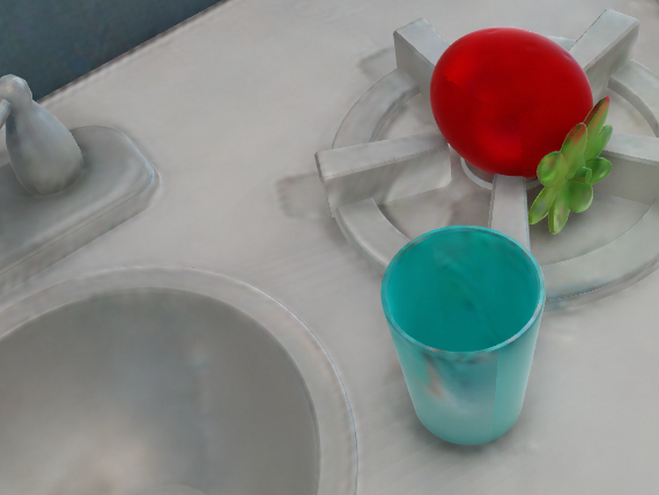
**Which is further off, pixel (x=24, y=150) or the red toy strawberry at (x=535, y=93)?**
pixel (x=24, y=150)

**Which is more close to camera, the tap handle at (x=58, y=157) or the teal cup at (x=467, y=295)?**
teal cup

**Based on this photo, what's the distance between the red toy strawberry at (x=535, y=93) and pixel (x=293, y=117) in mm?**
114

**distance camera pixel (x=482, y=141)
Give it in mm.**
271

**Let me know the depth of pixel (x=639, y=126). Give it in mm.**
311

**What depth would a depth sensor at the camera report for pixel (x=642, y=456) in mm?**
234

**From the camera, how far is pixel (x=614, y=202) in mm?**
291

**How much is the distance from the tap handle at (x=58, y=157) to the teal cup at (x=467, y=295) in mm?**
167

